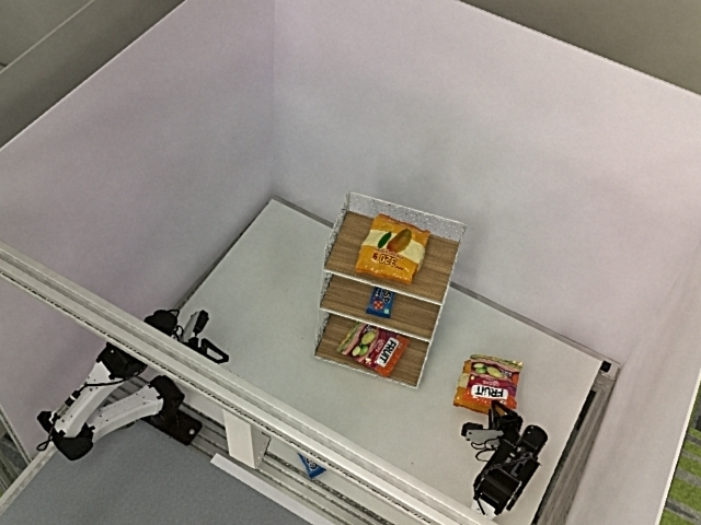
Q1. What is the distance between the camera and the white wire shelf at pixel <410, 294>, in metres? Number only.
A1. 2.02

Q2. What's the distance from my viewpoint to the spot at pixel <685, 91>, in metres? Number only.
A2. 1.73

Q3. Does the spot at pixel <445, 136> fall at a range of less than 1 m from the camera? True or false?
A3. False.

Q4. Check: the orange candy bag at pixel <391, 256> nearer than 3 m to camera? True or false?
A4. True.

